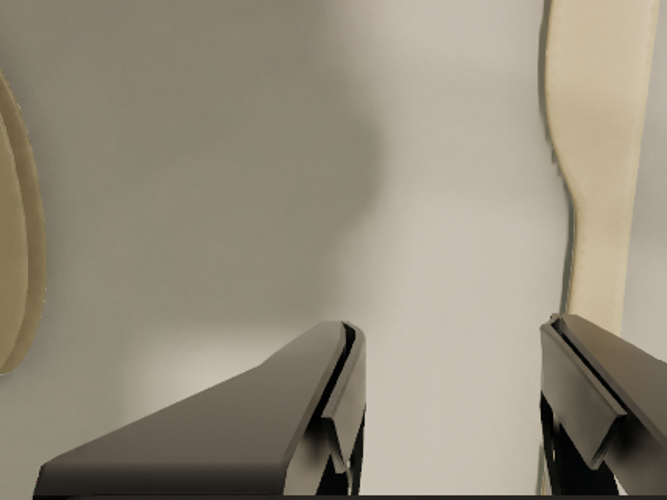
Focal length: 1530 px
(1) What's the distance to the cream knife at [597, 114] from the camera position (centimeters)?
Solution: 25 centimeters.
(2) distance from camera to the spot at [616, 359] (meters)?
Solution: 0.17 meters.
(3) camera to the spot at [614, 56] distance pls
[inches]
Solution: 10 inches.
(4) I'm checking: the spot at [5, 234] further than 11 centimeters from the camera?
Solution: Yes.
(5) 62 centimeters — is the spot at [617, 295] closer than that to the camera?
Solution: Yes.
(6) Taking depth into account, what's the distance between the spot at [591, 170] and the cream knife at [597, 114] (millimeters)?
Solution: 10 millimeters.
